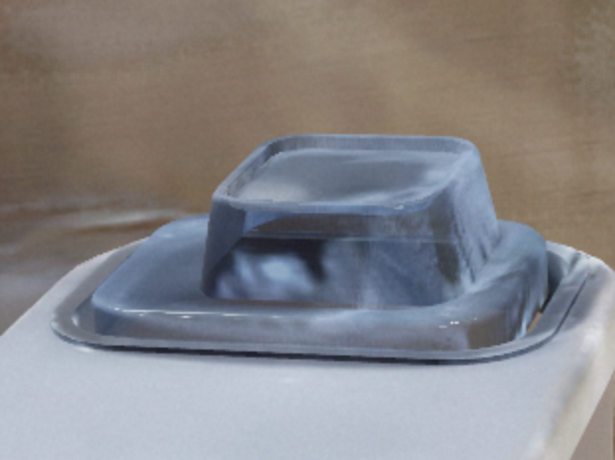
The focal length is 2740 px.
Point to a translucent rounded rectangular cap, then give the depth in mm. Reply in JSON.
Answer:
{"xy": [422, 247], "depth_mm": 419}

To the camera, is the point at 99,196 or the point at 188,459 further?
the point at 99,196

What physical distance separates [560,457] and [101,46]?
16.2cm

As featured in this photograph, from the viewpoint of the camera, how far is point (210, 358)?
0.421m

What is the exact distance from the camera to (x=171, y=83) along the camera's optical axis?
1.724 ft

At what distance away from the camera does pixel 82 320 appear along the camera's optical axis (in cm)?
44.4

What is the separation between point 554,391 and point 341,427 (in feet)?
0.106

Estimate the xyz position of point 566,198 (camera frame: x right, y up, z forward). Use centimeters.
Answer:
(5.2, 0.6, 54.7)

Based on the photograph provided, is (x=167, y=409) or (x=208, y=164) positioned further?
(x=208, y=164)

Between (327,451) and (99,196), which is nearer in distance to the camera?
(327,451)

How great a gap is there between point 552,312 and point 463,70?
0.118m

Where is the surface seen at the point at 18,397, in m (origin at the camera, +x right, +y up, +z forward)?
(-0.043, -0.025, 0.411)

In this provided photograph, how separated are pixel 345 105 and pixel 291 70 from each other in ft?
0.043

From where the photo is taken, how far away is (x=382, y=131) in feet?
1.758

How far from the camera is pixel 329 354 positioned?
41.6cm

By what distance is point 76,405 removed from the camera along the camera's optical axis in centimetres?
40.7

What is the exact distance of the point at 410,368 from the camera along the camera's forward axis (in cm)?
41.1

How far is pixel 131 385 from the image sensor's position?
412 mm
